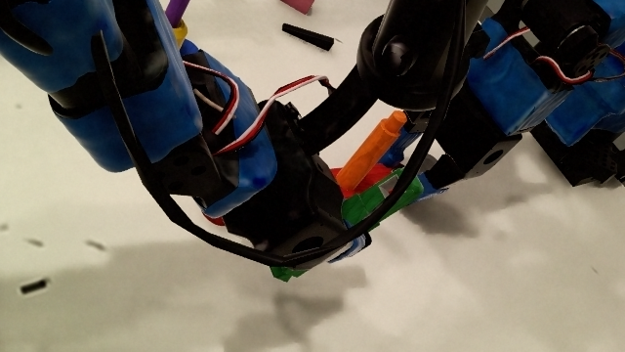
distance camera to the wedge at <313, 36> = 0.587 meters.
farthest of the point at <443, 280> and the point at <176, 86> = The point at <443, 280>.
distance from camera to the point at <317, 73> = 0.572 meters.
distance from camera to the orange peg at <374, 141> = 0.448 meters.
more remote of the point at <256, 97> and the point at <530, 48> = The point at <256, 97>.
